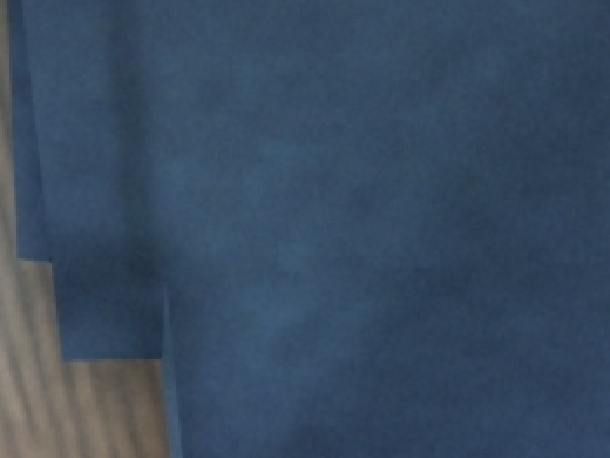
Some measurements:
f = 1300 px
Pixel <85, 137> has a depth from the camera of 8.2 cm.
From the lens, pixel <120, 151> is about 8.1 cm away.
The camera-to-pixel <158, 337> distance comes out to 8.7 cm.
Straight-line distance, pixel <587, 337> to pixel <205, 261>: 2.6 cm.
